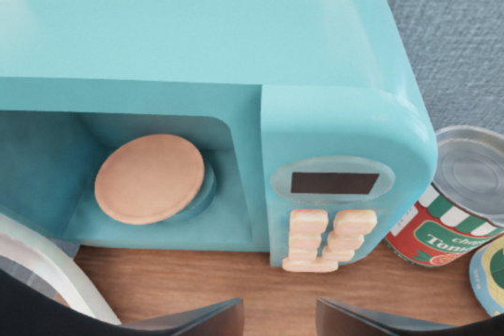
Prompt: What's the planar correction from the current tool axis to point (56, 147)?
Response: 155 millimetres to the left, then 26 millimetres up

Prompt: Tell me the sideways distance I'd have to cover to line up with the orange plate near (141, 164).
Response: 105 millimetres to the left

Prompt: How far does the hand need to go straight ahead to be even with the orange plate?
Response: about 129 millimetres

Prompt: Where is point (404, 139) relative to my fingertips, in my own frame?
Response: 38 millimetres to the right, then 61 millimetres up, then 9 millimetres forward

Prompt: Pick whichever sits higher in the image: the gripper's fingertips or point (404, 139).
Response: point (404, 139)

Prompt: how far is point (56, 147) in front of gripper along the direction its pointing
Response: about 115 millimetres

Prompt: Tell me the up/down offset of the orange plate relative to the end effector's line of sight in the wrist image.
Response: 8 millimetres up

